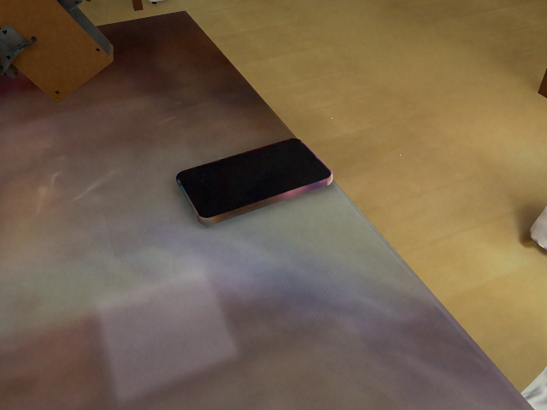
How far into the scene is the point at 384,321, counting from the camera? Reply in plain English.
That's 410mm.
How far into the scene is the smartphone near 232,184, counting from the camera? Reply in plain English.
That's 533mm.
How far into the scene is the point at 216,247, counting from the camera? Reply in plain English.
That's 478mm.
How far into the scene is the point at 376,306, counting from the camera? Reply in plain English.
That's 422mm.
